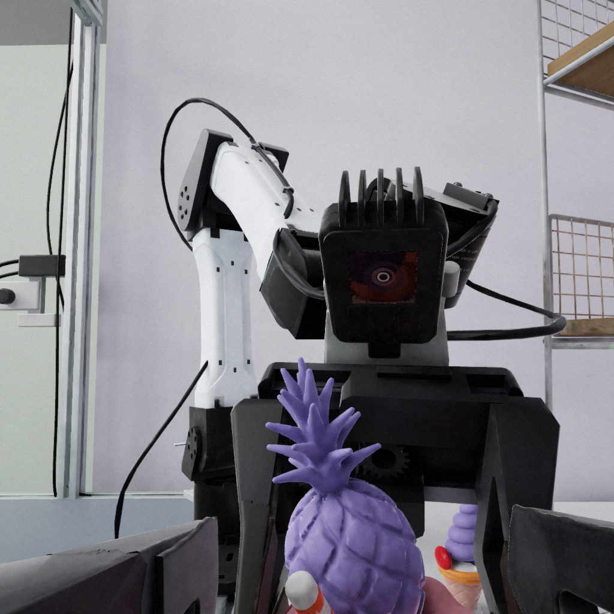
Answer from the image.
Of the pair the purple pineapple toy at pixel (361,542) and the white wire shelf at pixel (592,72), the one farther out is the white wire shelf.
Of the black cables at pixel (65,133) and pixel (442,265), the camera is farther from the black cables at pixel (65,133).
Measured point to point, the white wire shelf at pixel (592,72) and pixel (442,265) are 24.6 cm apart.
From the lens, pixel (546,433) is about 13.4 cm away.
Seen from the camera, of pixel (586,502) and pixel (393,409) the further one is pixel (586,502).
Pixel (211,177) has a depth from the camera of 45.2 cm.
